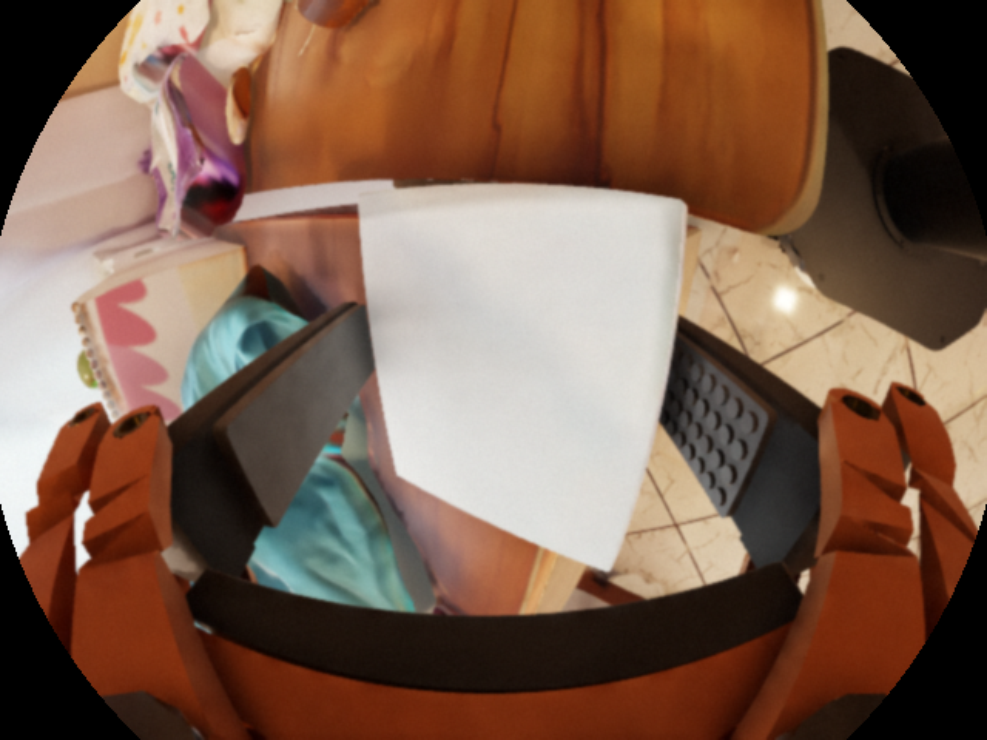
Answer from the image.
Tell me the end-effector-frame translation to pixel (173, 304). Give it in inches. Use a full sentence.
Using the gripper's own axes, the move from the fingertips to pixel (173, 304) is 6.6 inches to the left, 0.3 inches up and 1.1 inches forward.
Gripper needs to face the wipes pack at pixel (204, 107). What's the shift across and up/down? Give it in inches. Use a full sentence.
The planar move that aligns the end effector with the wipes pack is 7.4 inches to the left and 5.2 inches up.
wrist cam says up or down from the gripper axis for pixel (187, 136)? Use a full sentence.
Seen from the hand camera, aiming at pixel (187, 136) calls for a shift up.
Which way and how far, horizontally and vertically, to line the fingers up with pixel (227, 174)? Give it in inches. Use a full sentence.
Getting the TCP in line with pixel (227, 174) takes 6.7 inches to the left and 3.1 inches up.
